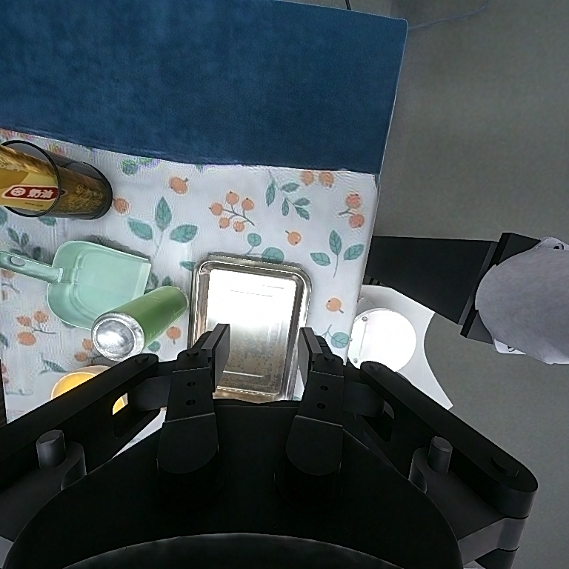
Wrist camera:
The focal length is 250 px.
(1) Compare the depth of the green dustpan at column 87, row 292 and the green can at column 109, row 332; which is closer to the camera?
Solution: The green can
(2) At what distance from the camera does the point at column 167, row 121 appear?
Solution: ~0.358 m
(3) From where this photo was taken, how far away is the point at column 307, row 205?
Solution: ~0.377 m
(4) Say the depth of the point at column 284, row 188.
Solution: ~0.373 m
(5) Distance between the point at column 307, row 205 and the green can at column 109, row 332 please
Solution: ~0.302 m
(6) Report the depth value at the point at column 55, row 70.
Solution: ~0.346 m
